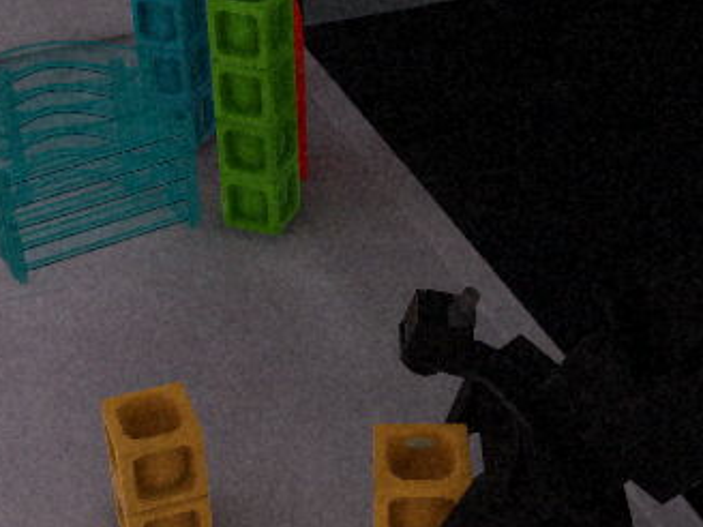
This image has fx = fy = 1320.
- the green cube near (x=251, y=5) range from camera: 865 mm
- the spot at (x=457, y=444) range from camera: 609 mm
- the spot at (x=689, y=337) range from camera: 535 mm
- the spot at (x=515, y=348) range from camera: 618 mm
- the spot at (x=155, y=429) range from camera: 674 mm
- the spot at (x=539, y=498) range from camera: 549 mm
- the spot at (x=622, y=498) camera range: 595 mm
- the spot at (x=515, y=348) to the green cube near (x=251, y=5) dist: 353 mm
